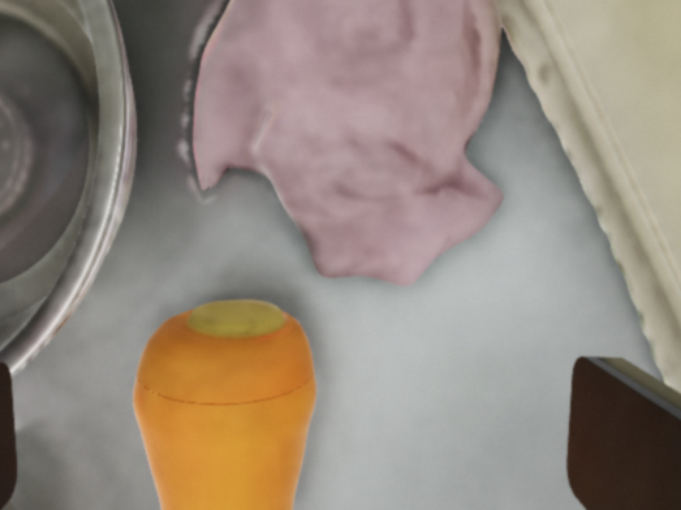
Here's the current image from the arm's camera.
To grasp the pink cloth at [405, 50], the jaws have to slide right.
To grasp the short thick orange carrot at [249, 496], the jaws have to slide left.
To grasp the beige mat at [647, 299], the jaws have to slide right.
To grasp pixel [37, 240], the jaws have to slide left.
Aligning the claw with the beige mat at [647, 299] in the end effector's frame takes 14.2 cm to the right and 1.2 cm down.
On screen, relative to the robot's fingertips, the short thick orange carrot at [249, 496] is lower.
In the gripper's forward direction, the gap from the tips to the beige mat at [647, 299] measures 15.5 cm.
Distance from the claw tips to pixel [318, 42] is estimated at 19.6 cm.
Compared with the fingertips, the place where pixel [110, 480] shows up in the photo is lower.
